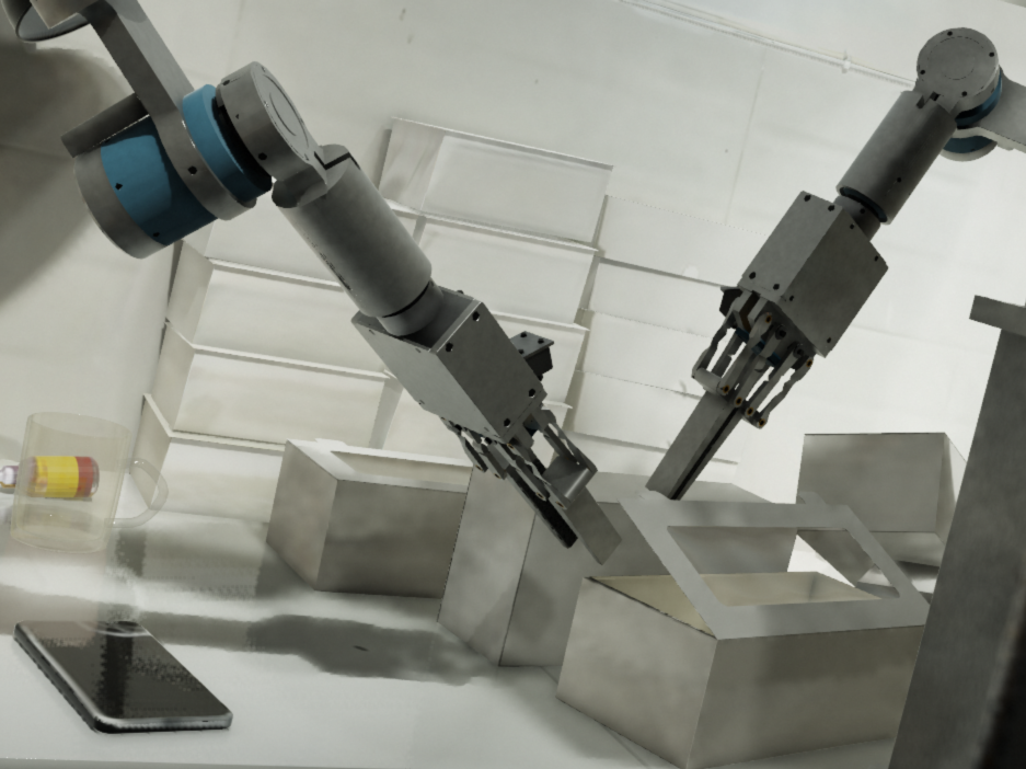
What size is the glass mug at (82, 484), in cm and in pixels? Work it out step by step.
Physical size ≈ 10.3 cm
Opposite edges: (17, 474), (166, 499)
Size in pixels = √((166 - 17)² + (499 - 474)²) = 151 px
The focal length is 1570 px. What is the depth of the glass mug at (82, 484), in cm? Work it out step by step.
Distance = focal length · physical size / size in pixels = 1570 · 10.3 / 151 = 107.1 cm
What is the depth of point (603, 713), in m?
1.01
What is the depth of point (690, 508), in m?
1.06
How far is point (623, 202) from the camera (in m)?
1.40
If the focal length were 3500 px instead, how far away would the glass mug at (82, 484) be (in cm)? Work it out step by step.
Distance = focal length · physical size / size in pixels = 3500 · 10.3 / 151 = 238.7 cm
